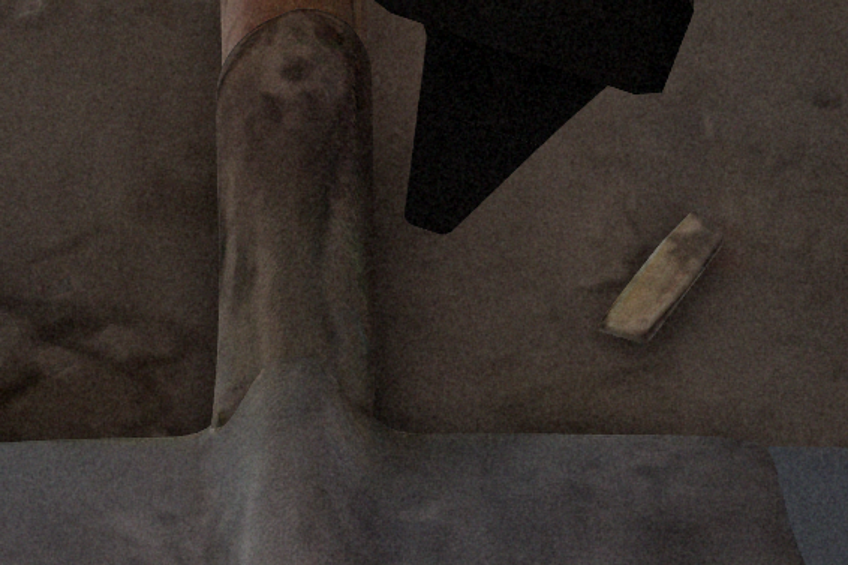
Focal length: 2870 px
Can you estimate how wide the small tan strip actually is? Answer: 0.014 metres
